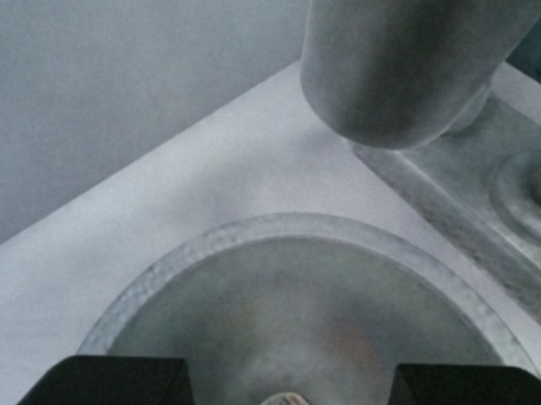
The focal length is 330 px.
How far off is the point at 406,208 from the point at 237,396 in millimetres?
114

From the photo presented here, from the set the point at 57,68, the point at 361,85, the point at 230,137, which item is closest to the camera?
the point at 361,85

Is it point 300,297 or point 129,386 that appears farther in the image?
point 300,297

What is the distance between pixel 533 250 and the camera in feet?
0.351

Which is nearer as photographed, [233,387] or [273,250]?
[273,250]

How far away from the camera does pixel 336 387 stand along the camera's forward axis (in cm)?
15.6

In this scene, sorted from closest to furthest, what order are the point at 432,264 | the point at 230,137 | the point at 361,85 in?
the point at 361,85, the point at 432,264, the point at 230,137

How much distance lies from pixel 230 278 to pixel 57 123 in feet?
0.282

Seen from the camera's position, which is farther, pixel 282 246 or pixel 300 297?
pixel 300 297

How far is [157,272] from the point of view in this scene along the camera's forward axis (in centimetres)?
12.3

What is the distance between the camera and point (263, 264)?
141 millimetres

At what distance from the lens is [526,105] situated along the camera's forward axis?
0.147 m

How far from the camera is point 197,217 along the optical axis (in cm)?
13.4

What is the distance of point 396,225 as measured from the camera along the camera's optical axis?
12.8 cm

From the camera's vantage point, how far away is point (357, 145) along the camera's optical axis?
0.138 meters

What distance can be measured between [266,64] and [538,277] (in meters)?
0.135

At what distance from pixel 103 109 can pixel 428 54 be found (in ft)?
0.389

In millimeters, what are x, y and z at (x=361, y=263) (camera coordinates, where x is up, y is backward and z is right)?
(-24, -131, 37)

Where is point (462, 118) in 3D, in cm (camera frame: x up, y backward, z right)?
(3.0, -11.4, 6.8)

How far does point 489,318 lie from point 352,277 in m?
0.049

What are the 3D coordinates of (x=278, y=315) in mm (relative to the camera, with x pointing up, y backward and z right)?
(-53, -158, 4)

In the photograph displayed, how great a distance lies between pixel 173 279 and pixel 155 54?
0.081m

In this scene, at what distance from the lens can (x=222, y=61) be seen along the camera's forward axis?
5.28 inches
